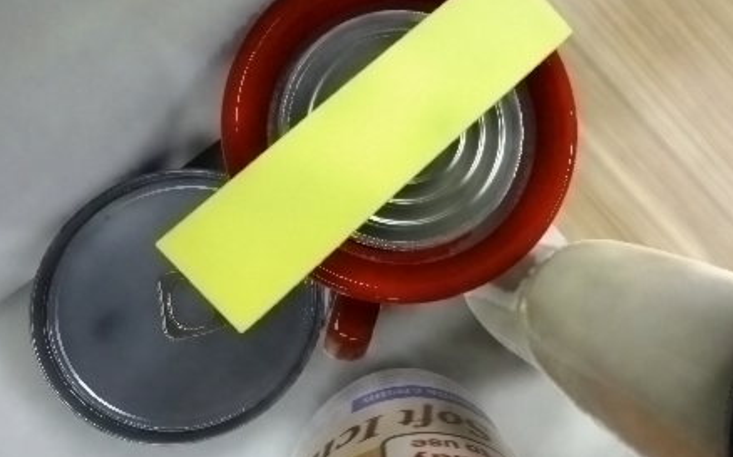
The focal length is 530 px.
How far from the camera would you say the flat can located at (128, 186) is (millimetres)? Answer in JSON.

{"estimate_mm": 188}

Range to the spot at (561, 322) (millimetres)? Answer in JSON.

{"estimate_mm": 101}

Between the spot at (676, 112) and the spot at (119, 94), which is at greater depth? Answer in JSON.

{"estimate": "spot at (676, 112)"}

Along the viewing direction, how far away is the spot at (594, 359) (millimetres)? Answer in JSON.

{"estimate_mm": 92}

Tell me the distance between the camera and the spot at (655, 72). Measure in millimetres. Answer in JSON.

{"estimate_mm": 256}

